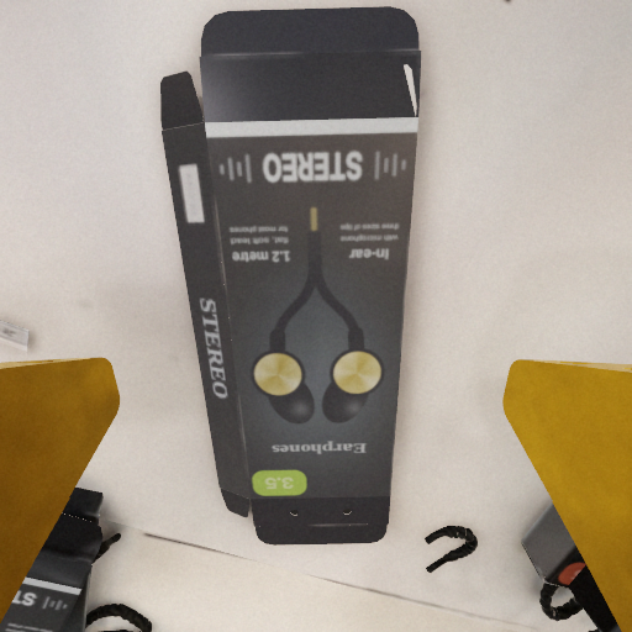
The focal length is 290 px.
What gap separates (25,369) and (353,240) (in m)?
0.094

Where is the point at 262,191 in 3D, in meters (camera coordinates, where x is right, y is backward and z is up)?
(-0.019, -0.102, 0.044)

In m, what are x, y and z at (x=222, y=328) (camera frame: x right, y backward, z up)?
(-0.038, -0.119, -0.005)

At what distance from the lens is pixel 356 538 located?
0.155 meters

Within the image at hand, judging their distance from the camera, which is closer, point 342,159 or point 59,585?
point 342,159

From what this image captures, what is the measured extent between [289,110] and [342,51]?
0.079 ft

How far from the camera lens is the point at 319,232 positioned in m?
0.106

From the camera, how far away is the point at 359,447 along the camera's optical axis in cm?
13.6

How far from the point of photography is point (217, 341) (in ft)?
0.402

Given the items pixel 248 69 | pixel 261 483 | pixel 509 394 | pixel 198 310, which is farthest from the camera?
pixel 261 483

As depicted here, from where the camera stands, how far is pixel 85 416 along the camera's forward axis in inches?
2.48

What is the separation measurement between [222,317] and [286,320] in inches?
1.03

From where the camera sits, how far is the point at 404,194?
10.3 cm

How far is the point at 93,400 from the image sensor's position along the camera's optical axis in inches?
2.56

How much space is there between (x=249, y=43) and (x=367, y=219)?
0.066m

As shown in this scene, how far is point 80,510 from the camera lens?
15.6 cm

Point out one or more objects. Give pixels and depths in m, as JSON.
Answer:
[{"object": "small white label", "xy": [20, 335], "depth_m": 0.128}, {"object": "black cord", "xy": [112, 610], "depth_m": 0.183}, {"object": "black earphone box", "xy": [317, 252], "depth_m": 0.109}]

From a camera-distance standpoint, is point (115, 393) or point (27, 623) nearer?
point (115, 393)
